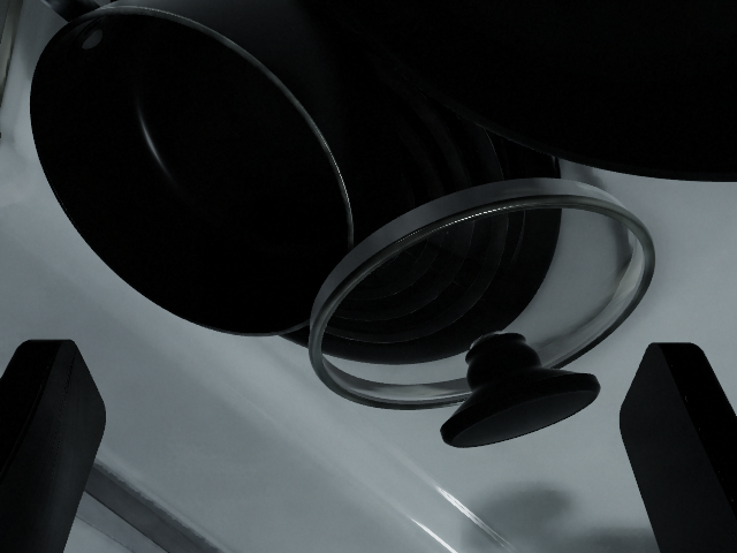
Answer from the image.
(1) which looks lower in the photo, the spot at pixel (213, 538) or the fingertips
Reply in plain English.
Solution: In the photo, the spot at pixel (213, 538) appears lower than the fingertips.
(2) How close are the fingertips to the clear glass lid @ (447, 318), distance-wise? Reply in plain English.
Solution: About 13.2 centimetres straight-line.
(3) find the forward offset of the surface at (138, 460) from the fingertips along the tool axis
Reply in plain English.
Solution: 12.7 centimetres more.
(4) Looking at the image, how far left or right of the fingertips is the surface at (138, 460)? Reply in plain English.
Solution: About 13.5 centimetres left.
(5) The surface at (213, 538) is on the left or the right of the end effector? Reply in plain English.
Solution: That's left.
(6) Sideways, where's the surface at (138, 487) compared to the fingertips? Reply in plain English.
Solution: Probably 13.3 centimetres left.
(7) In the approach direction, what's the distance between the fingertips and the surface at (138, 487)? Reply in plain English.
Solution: 11.4 centimetres or so.
